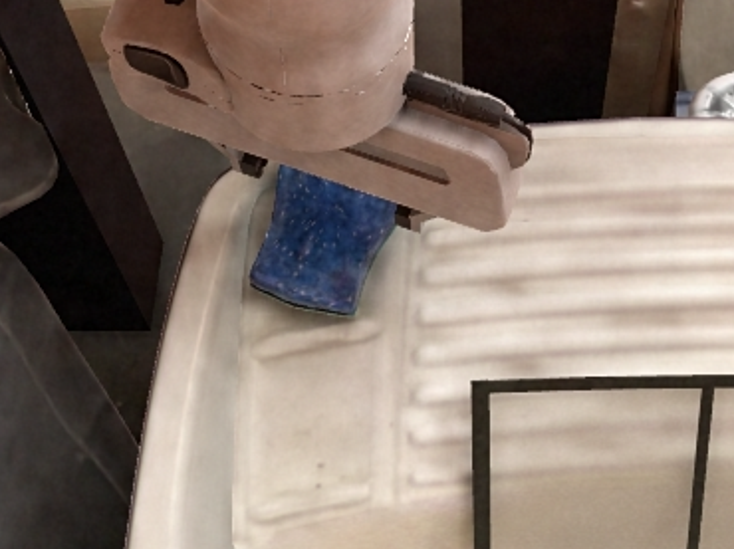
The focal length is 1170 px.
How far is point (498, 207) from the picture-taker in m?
0.556

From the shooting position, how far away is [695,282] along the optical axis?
667mm

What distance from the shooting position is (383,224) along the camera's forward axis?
0.672 m

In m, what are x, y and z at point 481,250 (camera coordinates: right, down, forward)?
(0.067, -0.014, 0.686)

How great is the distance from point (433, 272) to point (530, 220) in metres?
0.065

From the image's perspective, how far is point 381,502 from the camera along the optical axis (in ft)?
2.141

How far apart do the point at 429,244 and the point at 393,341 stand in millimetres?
62

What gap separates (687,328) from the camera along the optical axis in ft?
2.164

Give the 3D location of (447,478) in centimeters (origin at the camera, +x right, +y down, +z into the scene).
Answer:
(4.5, 11.5, 65.3)

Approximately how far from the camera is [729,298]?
660 millimetres

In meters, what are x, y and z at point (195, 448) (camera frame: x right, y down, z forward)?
(-0.086, 0.088, 0.602)

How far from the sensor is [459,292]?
680mm

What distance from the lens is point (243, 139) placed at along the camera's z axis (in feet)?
1.948

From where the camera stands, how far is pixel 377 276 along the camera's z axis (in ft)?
2.249
